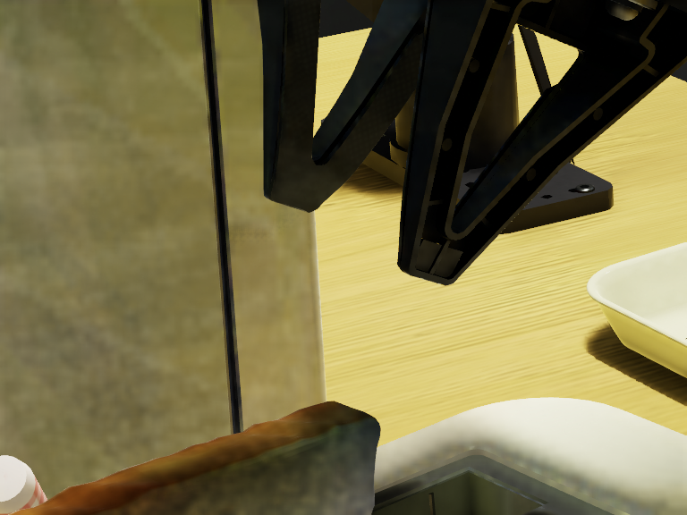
Calculate the distance from pixel (677,370) to pixel (260,262). (in cm)
roughly 32.6 cm
Which is closer to where the photo was taken from, pixel (582,243) or pixel (628,477)?
I'd say pixel (628,477).
how far pixel (296,242) from pixel (582,243)
(in cm)
45.9 cm
i need the depth for pixel (677,370)
(in cm)
Roughly 106.8 cm from the viewpoint.
How far would I have to move to get from pixel (488,327) to pixel (628,477) in a straight line? (in cm)
~54.4 cm
So how far away from us is pixel (296,242) in this picture? (in cm)
Approximately 79.0 cm.
How far from the camera would you say pixel (488,327) is? (in cm)
Close to 114.1 cm.
